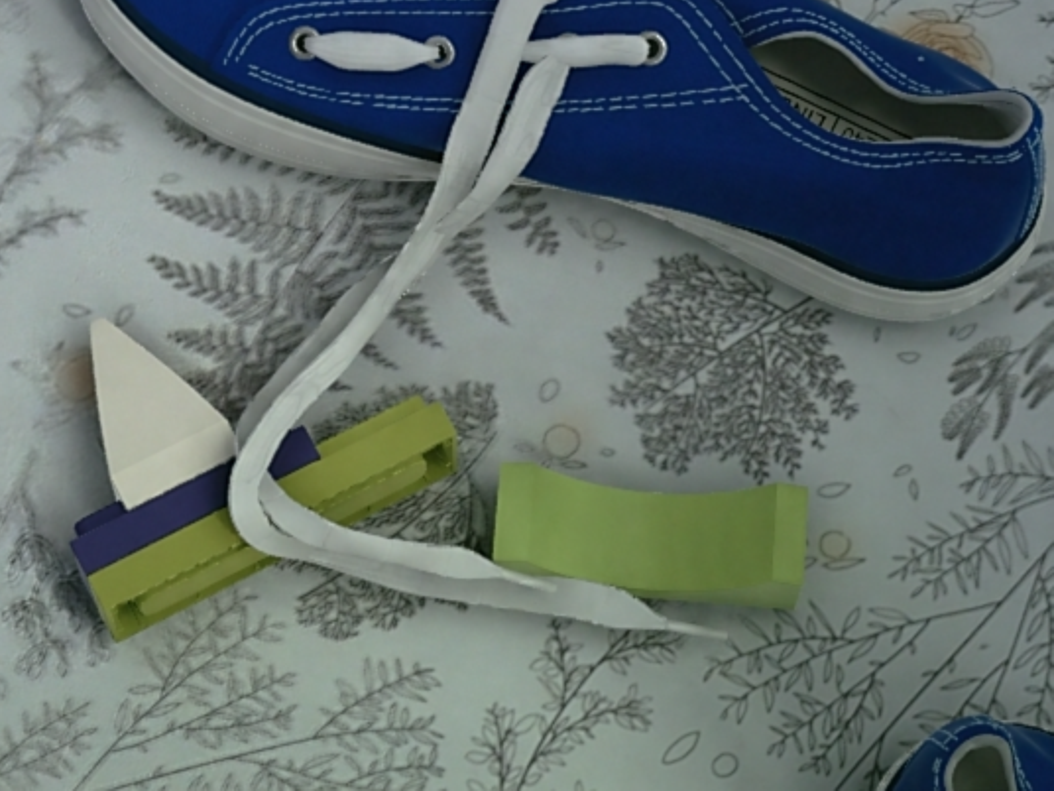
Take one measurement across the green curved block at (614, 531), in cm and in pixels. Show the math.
Real span ≈ 7.5 cm
Edge pixels: (495, 522), (805, 547)
Span in pixels = √((805 − 495)² + (547 − 522)²) = 311 px
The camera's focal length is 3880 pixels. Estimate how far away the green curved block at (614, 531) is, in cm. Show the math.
Depth = focal length × real span / span in pixels = 3880 × 7.5 / 311 = 93.6 cm
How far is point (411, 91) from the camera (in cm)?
96.2
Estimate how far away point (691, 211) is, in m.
0.958
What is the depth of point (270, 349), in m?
0.986
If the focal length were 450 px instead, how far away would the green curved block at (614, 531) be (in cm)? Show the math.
Depth = focal length × real span / span in pixels = 450 × 7.5 / 311 = 10.9 cm
